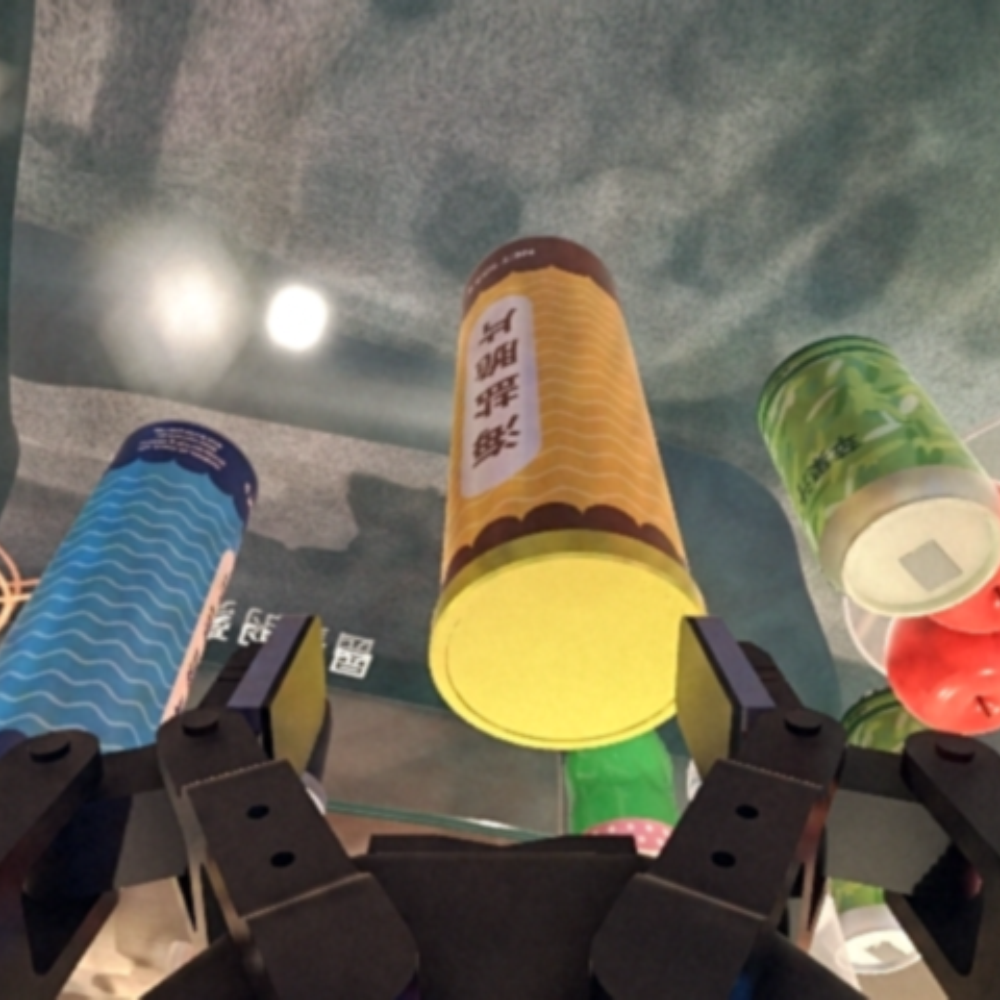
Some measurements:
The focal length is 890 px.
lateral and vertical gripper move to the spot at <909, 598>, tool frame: 15.3 cm right / 5.0 cm down
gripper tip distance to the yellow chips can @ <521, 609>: 4.1 cm
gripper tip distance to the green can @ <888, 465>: 19.8 cm
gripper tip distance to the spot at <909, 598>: 22.1 cm
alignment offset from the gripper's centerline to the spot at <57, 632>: 15.1 cm left / 5.1 cm down
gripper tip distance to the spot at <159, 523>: 23.1 cm
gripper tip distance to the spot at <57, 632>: 20.2 cm
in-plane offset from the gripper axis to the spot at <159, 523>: 13.6 cm left / 3.1 cm down
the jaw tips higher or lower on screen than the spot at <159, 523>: lower
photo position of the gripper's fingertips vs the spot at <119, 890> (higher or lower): higher
